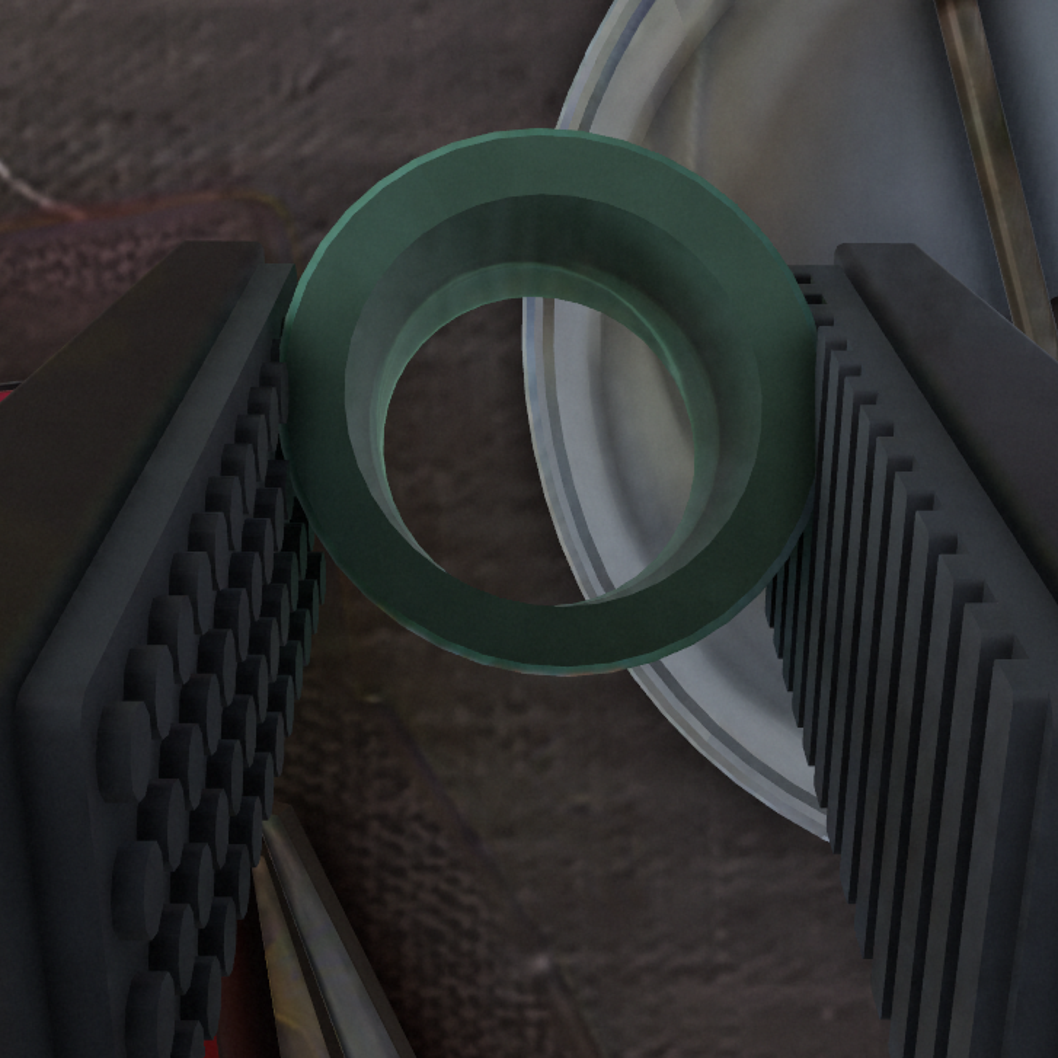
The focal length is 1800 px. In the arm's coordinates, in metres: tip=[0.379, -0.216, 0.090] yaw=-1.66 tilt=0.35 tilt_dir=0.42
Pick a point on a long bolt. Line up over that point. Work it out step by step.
Long bolt: at (993, 131)
Spot straight below the gripper: (660, 422)
Error right in the image: about 0.029 m
Error up in the image: about 0.026 m
Image right, in the arm's axes = (cos(yaw), sin(yaw)) = (cos(-1.66), sin(-1.66)) = (-0.089, -0.996)
Image up, in the arm's axes = (-sin(yaw), cos(yaw)) = (0.996, -0.089)
Move = error right * image right + error up * image up = 0.029 * (-0.089, -0.996) + 0.026 * (0.996, -0.089) = (0.023, -0.031) m
Goal = tip + move = (0.379, -0.216) + (0.023, -0.031) = (0.402, -0.247) m
Length of the move = sqrt(0.023^2 + (-0.031)^2) = 0.039 m
Lined up before moving (within 0.02 m)? 0.039 >= 0.02, so no
